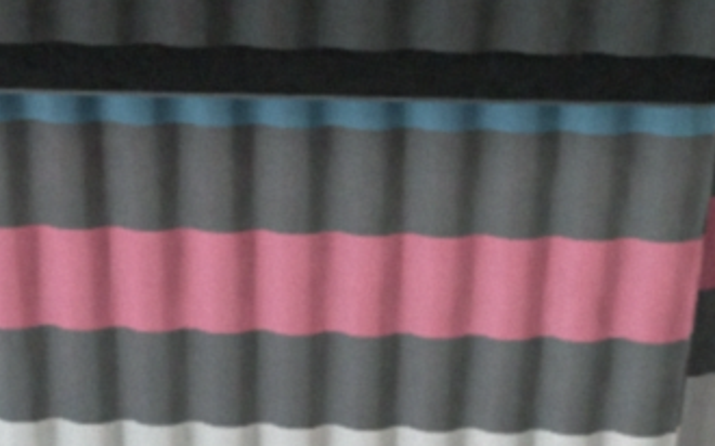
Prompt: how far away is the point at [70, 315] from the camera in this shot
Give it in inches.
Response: 2.5 inches.

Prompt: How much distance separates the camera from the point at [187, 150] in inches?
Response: 2.4 inches.

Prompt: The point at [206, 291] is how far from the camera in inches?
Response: 2.5 inches.

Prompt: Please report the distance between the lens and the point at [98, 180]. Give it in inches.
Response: 2.4 inches.

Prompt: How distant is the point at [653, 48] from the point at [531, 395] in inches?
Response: 0.8 inches.

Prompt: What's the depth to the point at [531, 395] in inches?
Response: 2.5 inches.

